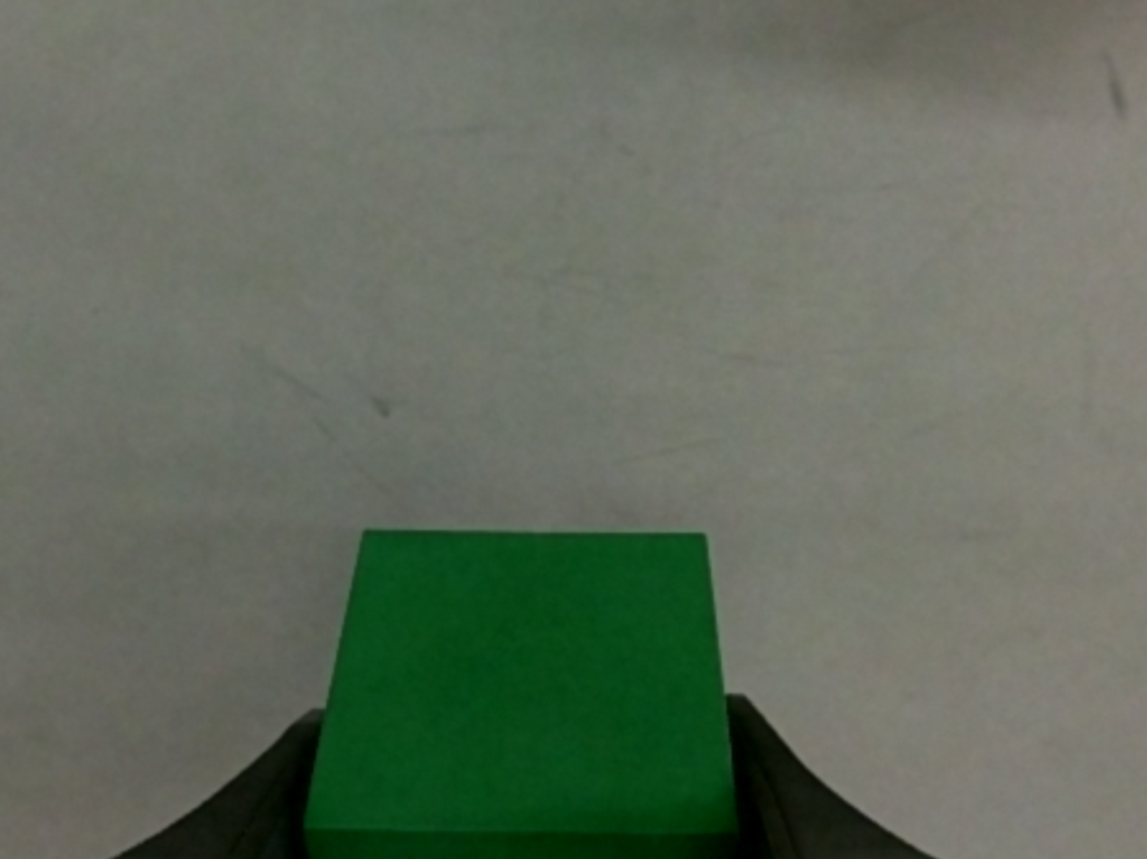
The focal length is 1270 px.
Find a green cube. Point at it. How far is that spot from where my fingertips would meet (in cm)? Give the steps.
Where the fingertips would meet: pixel (531, 759), depth ≈ 18.1 cm
Green cube: pixel (449, 786), depth ≈ 14.8 cm
Ahead = object depth - fingertip depth = 14.8 - 18.1 = -3.3 cm
Right of the fingertips ≈ -0.9 cm
Down from the fingertips ≈ -0.7 cm
Total distance = √(ahead² + right² + down²) = √((-3.3)² + (-0.9)² + (-0.7)²) = 3.5 cm
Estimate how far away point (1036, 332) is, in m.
0.216
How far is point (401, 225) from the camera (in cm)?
20.6
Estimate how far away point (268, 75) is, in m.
0.191
